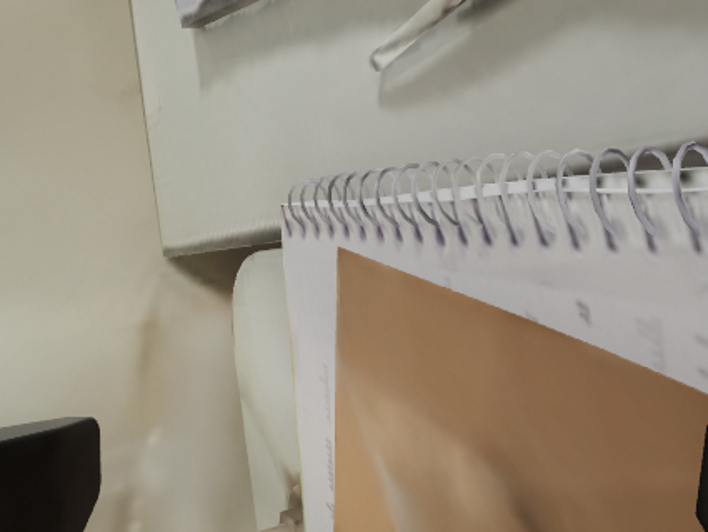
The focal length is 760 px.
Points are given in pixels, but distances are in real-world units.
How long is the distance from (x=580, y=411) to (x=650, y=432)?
13 mm

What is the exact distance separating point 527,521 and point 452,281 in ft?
0.16

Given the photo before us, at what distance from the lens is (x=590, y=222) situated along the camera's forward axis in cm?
12.2

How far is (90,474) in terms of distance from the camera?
99 millimetres

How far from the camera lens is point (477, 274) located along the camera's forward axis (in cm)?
15.1

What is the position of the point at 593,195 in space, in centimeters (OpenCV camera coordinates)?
(3.7, -1.1, 11.6)

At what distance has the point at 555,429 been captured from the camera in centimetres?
12.1

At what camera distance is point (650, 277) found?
0.11 metres

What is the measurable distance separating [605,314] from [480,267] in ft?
0.10

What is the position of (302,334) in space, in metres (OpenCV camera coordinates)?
(-0.015, 0.020, 0.223)

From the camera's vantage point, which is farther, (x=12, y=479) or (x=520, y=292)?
(x=520, y=292)

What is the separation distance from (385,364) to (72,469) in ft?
0.28

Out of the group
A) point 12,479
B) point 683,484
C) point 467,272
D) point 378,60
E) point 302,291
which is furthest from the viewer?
point 302,291

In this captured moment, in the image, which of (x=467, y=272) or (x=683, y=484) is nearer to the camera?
(x=683, y=484)

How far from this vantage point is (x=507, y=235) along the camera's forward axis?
0.14 meters

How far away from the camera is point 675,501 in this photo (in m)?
0.10

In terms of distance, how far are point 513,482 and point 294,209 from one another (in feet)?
0.36

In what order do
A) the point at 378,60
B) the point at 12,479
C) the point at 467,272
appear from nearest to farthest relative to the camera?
the point at 12,479
the point at 467,272
the point at 378,60

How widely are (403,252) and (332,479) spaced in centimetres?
7.9

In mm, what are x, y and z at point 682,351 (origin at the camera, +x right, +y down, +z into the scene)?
(47, 12, 111)

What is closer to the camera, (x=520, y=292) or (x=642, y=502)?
(x=642, y=502)

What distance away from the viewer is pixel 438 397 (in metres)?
0.15

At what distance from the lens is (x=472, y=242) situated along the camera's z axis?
0.494ft
